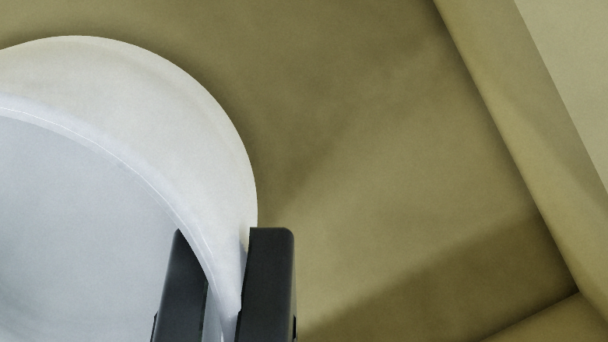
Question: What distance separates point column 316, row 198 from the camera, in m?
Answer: 0.212 metres.

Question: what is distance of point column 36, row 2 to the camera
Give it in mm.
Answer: 199 millimetres.

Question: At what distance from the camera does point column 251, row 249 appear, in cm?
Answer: 13.6 centimetres.

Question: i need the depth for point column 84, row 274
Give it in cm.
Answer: 20.7 centimetres.

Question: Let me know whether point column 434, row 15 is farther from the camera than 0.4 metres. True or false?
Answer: False.

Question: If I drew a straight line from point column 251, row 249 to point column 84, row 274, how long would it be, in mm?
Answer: 84 millimetres.

